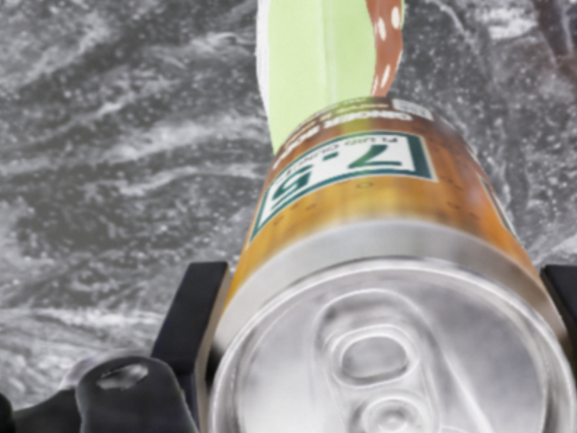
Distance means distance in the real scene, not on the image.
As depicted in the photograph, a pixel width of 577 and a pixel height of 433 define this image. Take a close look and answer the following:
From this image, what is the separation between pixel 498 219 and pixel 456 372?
3.2 cm

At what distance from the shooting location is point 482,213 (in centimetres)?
12.8

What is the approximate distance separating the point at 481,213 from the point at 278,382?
0.043 meters

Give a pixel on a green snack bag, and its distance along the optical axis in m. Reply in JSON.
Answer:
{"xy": [351, 10], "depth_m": 0.302}

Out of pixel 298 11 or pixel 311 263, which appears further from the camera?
pixel 298 11

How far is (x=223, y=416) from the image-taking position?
120 millimetres

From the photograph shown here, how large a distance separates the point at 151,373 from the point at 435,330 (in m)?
0.039

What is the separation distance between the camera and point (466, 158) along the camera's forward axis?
6.51 inches

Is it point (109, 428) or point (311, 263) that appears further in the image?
point (311, 263)

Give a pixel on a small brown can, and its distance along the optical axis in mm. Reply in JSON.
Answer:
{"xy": [353, 350], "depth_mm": 114}

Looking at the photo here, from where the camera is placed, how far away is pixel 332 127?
17.4 cm

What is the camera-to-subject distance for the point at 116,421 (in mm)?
93

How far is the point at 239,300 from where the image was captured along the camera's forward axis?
11.7cm

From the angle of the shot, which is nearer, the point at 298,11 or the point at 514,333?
the point at 514,333

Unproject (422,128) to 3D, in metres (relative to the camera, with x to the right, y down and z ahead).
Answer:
(0.029, -0.019, 0.170)

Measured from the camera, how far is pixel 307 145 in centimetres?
17.0

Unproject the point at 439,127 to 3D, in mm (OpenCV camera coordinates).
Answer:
(34, -20, 179)

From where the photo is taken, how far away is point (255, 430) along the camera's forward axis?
12.0 cm
